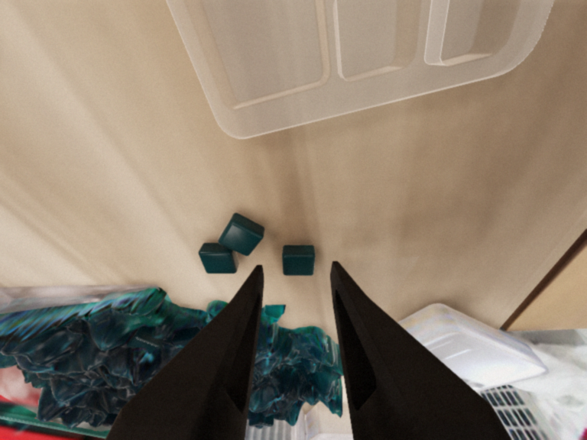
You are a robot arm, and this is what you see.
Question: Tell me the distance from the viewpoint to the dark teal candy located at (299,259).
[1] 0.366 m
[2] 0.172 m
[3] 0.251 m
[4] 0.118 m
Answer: 4

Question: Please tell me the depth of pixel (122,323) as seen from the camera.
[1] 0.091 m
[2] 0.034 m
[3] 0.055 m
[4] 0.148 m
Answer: 4

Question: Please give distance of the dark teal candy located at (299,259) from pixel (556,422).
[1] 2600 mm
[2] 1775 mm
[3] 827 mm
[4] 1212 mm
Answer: 2

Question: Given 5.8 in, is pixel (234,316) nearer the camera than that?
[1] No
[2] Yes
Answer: 2

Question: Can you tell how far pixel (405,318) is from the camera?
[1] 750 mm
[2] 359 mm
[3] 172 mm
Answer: 3

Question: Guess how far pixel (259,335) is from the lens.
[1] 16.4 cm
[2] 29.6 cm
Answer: 1

